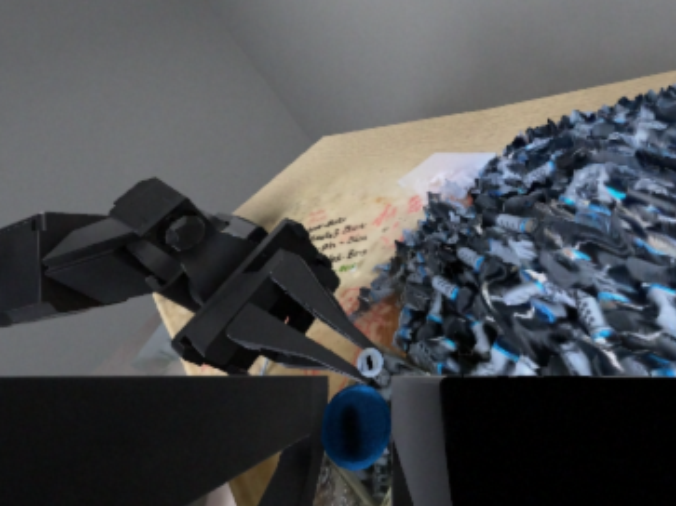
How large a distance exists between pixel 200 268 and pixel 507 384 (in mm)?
189

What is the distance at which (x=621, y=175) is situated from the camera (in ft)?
0.612

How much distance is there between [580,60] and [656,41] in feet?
0.998

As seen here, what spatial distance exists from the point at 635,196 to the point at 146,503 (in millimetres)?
283

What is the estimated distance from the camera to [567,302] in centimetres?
19.0

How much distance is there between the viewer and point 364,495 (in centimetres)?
23.4

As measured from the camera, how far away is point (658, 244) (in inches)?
6.88

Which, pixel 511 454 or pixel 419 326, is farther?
pixel 419 326

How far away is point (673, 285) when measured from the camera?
16.2cm

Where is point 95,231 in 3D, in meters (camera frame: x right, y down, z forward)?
(-0.220, -0.028, 0.338)

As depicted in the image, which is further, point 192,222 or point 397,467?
point 192,222

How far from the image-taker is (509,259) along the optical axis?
221mm

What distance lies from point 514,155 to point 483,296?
0.249m

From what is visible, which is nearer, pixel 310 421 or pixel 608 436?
pixel 608 436

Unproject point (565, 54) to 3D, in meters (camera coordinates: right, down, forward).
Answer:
(1.202, -1.049, 1.252)

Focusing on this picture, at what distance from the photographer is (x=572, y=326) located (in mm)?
188

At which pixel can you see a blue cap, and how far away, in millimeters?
[360, 426], 70 millimeters

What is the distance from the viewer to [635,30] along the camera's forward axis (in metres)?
0.994
